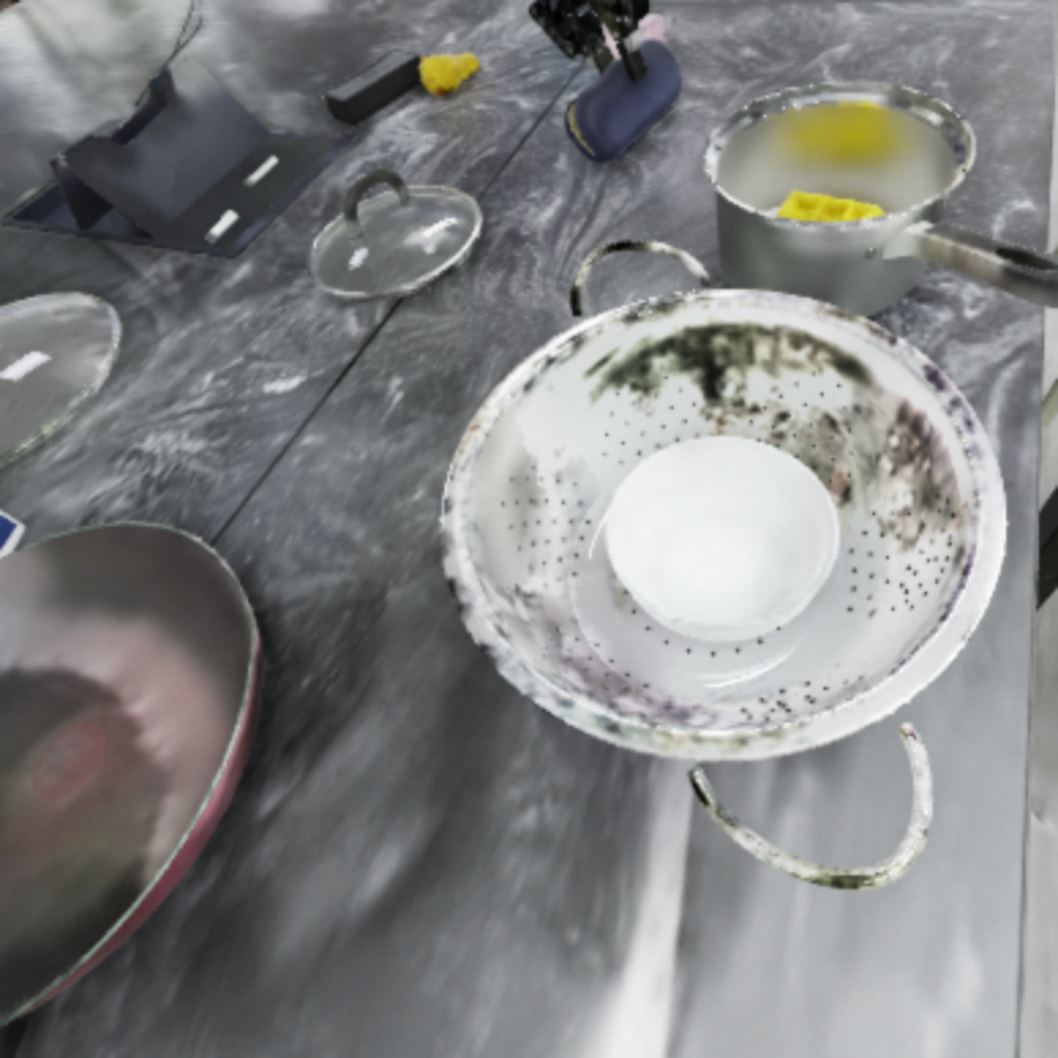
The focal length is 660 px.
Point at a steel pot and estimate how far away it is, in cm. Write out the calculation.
Pixel: (903, 151)
Edge pixels: (893, 84), (901, 296)
Size in the image = sqrt((901 - 893)^2 + (296 - 84)^2) = 212 px
Physical size: about 16.0 cm
Depth = focal length * physical size / size in the image = 660 * 16.0 / 212 = 49.8 cm
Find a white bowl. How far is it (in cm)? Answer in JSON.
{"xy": [723, 538], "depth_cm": 38.6}
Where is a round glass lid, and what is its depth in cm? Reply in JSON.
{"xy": [34, 355], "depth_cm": 57.0}
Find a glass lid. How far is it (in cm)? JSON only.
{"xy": [355, 265], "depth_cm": 58.8}
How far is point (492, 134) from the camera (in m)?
0.73
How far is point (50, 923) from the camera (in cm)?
33.3
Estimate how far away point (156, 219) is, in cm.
71.3
